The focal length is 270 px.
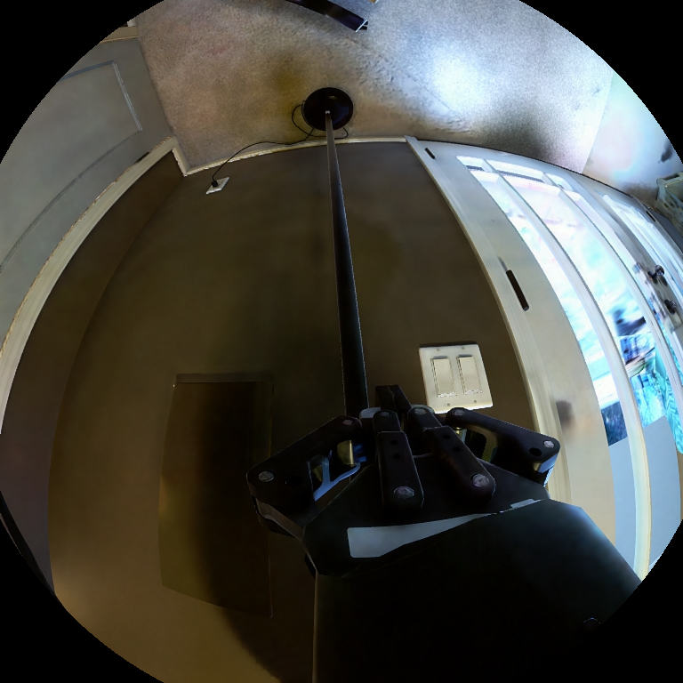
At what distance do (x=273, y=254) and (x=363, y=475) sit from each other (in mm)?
582

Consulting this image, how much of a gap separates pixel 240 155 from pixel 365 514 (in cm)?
142.2

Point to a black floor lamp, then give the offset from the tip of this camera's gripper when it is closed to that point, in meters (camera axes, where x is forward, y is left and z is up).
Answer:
[323,108], offset (0.659, 0.107, 1.032)

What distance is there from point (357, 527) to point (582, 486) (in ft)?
1.646

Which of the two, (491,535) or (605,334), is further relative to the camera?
(605,334)

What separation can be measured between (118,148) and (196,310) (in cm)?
82.8

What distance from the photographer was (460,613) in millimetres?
20

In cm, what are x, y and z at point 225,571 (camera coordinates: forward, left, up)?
(26.0, 17.1, -34.0)

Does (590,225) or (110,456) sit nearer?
(110,456)

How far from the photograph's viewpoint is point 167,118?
29.46 inches

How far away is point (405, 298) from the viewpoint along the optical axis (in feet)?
1.603

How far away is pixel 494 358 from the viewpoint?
0.411m

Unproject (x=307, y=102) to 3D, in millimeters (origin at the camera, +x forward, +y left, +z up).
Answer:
(803, 146, 1021)

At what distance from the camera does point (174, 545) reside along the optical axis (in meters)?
0.276

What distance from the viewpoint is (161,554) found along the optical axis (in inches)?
10.40

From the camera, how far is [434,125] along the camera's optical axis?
0.902m

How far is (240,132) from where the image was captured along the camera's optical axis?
913 millimetres

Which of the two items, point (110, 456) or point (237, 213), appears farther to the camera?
point (237, 213)
